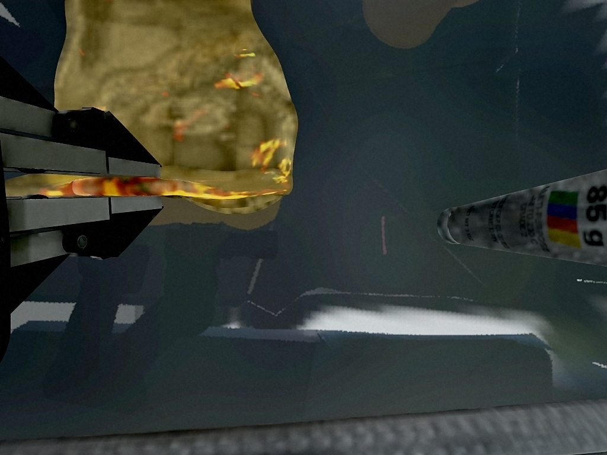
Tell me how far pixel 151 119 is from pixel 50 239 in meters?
0.140

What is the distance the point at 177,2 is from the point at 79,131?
0.211 m

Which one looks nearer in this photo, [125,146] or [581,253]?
[125,146]

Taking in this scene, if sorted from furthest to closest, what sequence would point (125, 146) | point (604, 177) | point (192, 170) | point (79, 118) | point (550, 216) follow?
1. point (192, 170)
2. point (550, 216)
3. point (604, 177)
4. point (125, 146)
5. point (79, 118)

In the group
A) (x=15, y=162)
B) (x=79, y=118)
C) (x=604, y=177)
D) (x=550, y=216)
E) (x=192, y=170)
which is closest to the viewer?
(x=15, y=162)

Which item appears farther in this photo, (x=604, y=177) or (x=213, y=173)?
(x=213, y=173)

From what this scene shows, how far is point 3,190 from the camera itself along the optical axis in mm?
65

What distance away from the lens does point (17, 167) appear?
0.082 metres

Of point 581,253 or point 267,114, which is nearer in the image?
point 581,253

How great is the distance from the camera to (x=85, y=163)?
10.5 cm

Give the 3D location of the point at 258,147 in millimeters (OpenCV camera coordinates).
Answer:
(-31, -56, 224)

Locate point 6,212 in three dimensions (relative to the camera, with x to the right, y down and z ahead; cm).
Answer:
(-6.1, -0.3, 6.6)

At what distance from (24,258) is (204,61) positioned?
18.6 cm

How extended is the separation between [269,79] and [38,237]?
7.48 inches

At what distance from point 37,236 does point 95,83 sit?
185 mm

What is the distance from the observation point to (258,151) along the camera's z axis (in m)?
0.223

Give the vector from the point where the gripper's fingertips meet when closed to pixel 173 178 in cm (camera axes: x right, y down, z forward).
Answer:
(0.3, -1.0, 4.2)

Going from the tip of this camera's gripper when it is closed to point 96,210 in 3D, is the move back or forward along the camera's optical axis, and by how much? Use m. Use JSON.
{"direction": "back", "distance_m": 0.042}

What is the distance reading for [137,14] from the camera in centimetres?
24.8

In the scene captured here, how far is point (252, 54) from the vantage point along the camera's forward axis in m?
0.227

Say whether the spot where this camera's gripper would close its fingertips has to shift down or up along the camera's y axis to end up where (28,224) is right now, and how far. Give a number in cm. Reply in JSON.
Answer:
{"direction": "down", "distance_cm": 1.9}

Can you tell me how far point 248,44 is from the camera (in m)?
0.238

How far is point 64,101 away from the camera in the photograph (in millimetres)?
222

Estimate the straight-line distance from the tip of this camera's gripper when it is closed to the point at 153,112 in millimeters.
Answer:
83

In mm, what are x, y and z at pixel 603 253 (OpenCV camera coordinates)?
(146, 13, 156)

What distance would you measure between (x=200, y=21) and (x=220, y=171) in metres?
0.131

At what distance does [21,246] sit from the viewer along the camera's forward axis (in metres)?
0.088
